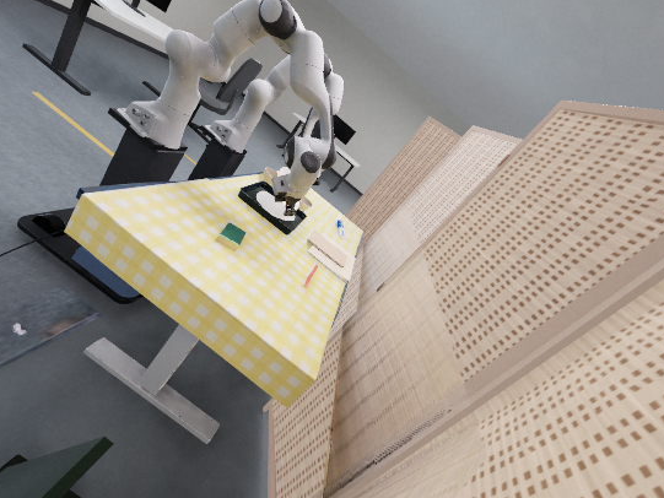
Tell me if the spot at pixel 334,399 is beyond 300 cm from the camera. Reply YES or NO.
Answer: NO.
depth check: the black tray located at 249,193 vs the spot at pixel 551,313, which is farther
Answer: The black tray located at 249,193.
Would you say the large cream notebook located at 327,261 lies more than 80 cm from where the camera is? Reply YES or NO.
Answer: YES.
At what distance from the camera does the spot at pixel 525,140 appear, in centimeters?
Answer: Approx. 86 cm.
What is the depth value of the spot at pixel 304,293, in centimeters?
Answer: Approx. 96 cm.
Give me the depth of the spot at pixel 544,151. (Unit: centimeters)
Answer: Approx. 80 cm.
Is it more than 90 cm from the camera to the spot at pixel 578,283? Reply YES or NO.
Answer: NO.
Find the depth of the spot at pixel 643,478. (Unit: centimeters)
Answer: Approx. 30 cm.
